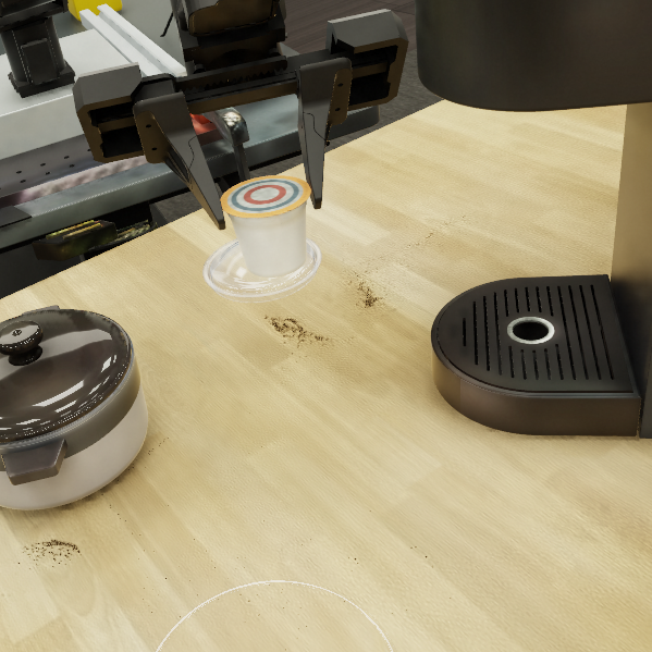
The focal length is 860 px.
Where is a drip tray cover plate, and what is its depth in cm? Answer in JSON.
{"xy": [465, 303], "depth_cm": 54.0}
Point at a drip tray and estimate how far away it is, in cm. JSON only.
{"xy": [590, 410], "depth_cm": 46.1}
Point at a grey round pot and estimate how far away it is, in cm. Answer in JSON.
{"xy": [122, 435], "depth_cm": 49.6}
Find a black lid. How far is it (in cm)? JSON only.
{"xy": [62, 352], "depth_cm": 49.9}
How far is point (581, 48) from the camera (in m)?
0.349
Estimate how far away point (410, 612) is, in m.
0.405
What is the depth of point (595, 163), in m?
0.716
